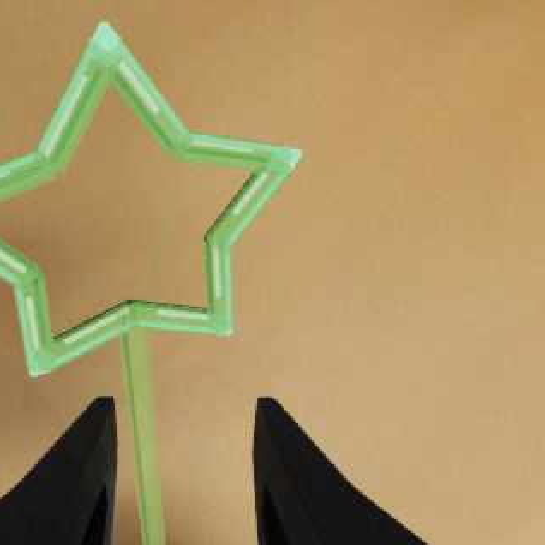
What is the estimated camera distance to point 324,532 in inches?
2.57

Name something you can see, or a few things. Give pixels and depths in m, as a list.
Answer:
- green star-topped stick [179,144]: 0.070 m

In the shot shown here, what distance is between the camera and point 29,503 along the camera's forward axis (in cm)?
6.7

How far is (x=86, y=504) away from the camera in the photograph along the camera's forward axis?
78mm

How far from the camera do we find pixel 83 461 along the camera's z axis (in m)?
0.078
